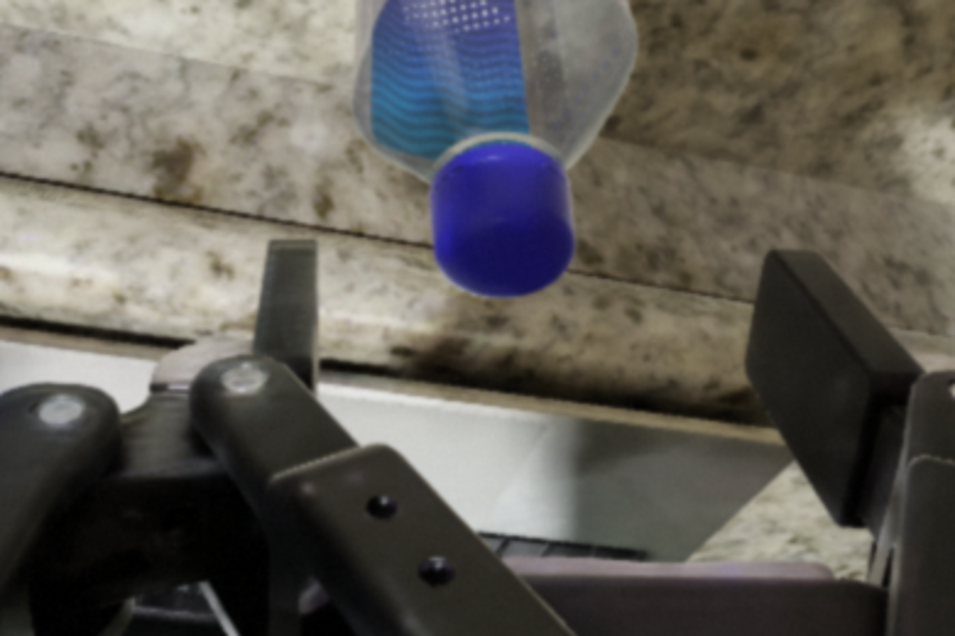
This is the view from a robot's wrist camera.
Ignoring sideways offset, the point at (478, 201) is ahead of the fingertips along the gripper's pointing direction by 62mm.
The point at (444, 170) sits 77mm from the gripper's fingertips.
